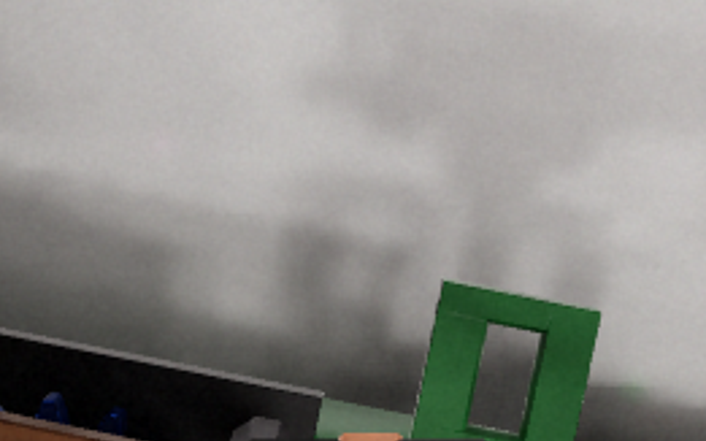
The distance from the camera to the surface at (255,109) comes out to 25.7 cm.
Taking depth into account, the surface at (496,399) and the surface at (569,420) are 3.9 cm apart.
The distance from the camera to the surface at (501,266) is 25.9 cm.
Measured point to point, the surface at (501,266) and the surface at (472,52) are 3.7 cm apart.
